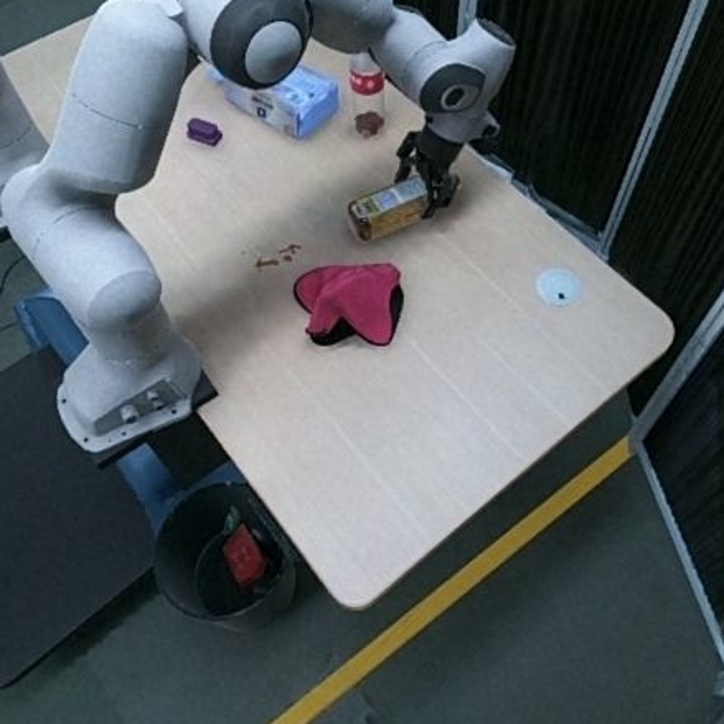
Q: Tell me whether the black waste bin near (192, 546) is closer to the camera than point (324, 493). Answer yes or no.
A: no
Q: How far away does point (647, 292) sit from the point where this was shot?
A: 1.52 m
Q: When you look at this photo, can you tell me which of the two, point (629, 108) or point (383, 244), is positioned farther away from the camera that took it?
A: point (629, 108)
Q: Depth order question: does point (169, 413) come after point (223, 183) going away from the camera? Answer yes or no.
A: no
